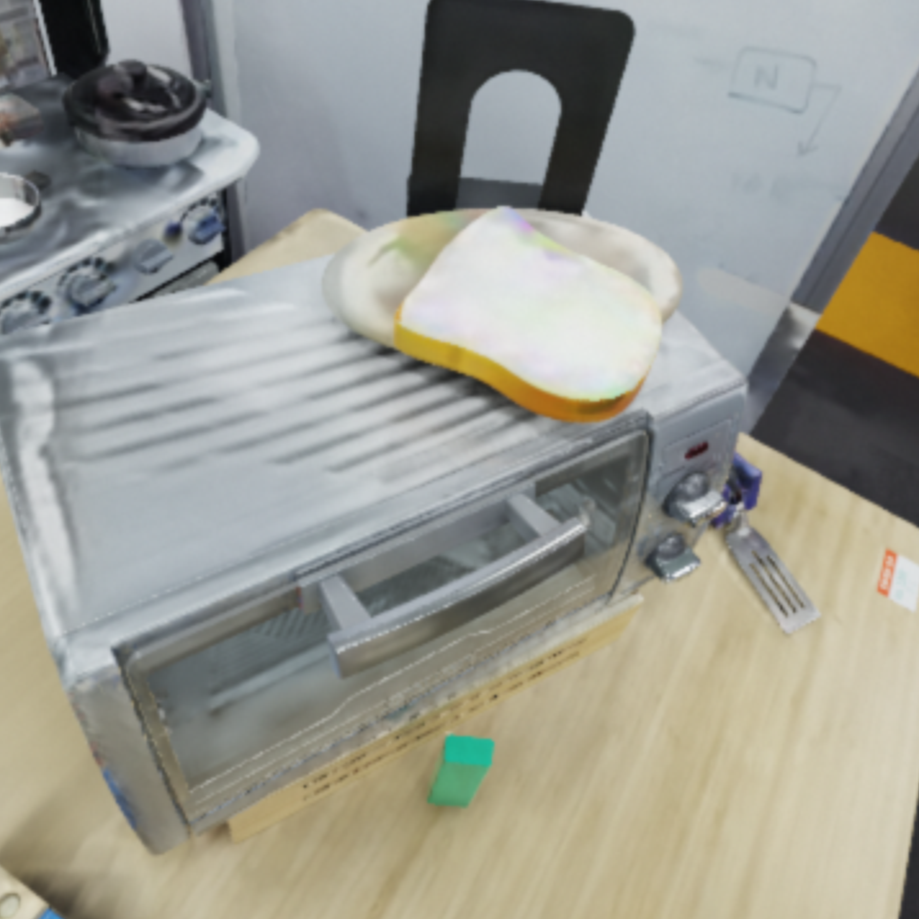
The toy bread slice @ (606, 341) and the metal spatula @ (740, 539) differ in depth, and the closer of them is the toy bread slice.
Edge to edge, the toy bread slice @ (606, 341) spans 13.5 cm.
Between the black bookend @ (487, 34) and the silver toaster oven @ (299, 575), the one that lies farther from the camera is the black bookend.
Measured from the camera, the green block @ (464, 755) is 47.3 cm away.
